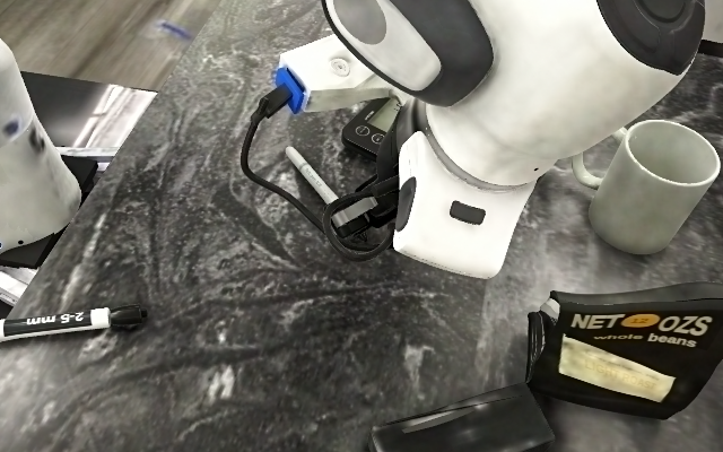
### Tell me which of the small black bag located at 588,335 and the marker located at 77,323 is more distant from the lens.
The marker.

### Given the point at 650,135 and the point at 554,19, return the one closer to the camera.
The point at 554,19.

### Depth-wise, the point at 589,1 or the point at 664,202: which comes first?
The point at 589,1.

